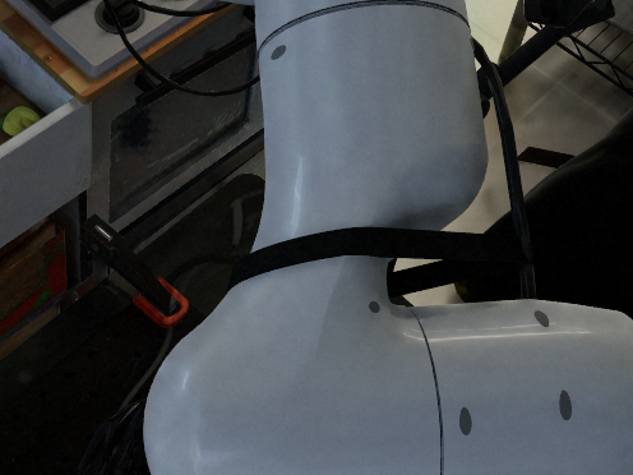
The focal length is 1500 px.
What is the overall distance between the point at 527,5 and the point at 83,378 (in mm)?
432

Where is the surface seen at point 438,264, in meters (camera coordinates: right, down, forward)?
(0.062, 0.014, 0.767)

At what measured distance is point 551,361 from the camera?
68.8cm

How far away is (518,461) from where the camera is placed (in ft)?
2.228

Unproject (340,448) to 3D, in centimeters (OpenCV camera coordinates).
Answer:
(1.0, 9.4, 66.1)

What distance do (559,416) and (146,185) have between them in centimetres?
114.2

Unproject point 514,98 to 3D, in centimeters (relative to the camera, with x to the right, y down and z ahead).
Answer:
(30.1, -21.0, 229.8)

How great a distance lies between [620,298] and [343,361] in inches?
54.00

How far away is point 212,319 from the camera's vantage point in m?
0.699

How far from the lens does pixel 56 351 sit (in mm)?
1163

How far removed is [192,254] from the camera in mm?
1230

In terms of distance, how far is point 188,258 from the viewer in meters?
1.228

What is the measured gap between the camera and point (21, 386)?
114.2 cm

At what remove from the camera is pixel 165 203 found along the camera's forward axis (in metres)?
1.813

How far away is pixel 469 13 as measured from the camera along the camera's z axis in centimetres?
238.6
